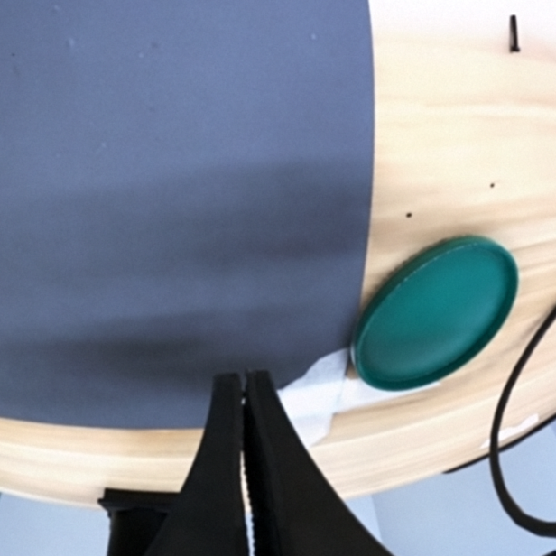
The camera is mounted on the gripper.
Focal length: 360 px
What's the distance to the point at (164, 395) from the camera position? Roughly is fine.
Approx. 16 centimeters
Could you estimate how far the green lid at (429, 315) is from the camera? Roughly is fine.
Approx. 15 centimeters
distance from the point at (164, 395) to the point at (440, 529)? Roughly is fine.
Approx. 127 centimeters
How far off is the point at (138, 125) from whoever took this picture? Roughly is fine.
Approx. 9 centimeters
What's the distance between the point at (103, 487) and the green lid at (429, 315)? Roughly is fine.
Approx. 28 centimeters
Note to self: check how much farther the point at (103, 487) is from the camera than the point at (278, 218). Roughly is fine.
Approx. 13 centimeters
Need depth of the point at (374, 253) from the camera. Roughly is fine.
Approx. 13 centimeters
